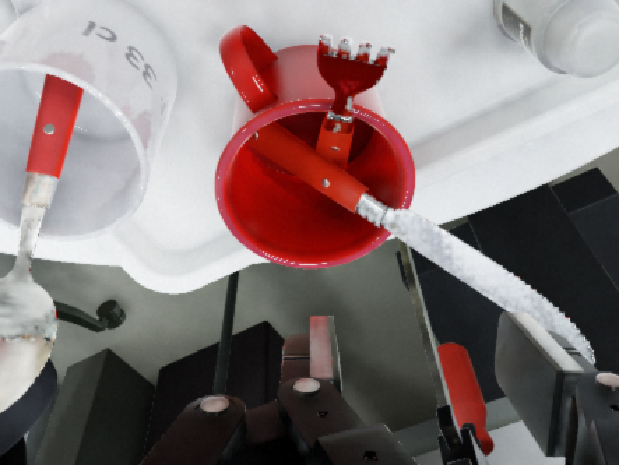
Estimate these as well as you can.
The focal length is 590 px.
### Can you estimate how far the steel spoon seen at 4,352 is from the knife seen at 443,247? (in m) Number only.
0.191

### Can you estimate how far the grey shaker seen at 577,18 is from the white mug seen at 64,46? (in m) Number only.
0.202

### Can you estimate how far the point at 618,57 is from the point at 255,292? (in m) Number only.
1.206

